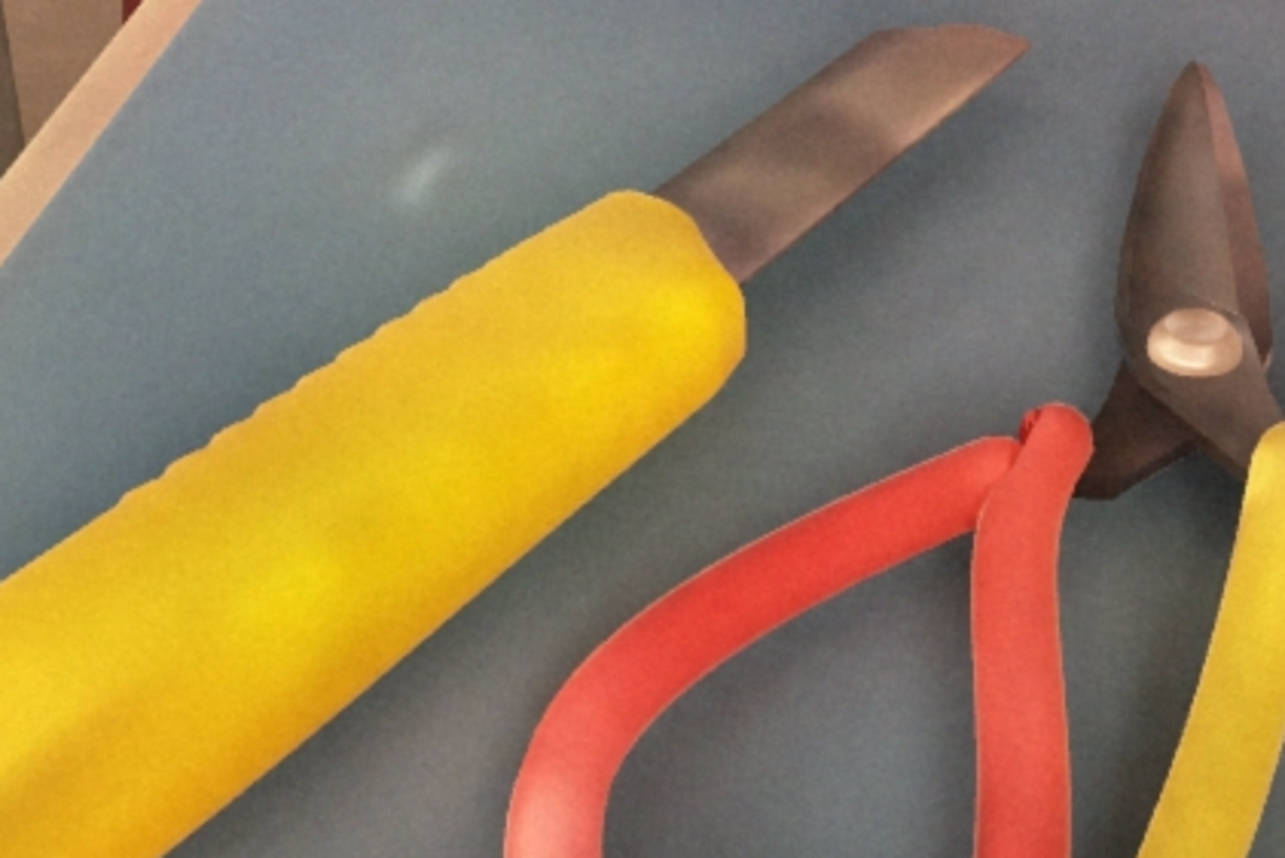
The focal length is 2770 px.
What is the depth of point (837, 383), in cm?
27.5
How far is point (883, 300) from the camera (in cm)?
28.8
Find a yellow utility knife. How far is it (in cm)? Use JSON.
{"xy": [318, 541], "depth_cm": 22.2}
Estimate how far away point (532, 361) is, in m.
0.24
